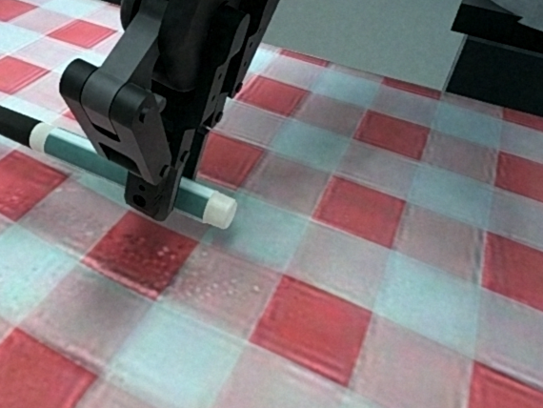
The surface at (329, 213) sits 28.8 centimetres from the camera.
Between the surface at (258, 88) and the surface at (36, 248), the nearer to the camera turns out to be the surface at (36, 248).
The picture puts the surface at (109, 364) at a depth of 20.4 centimetres.
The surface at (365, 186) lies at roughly 31.0 centimetres from the camera.
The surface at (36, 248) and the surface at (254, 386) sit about 11.4 centimetres from each other.
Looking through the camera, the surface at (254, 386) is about 21.0 centimetres away.
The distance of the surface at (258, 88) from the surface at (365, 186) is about 11.2 centimetres.
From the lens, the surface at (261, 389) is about 21.0 centimetres away.
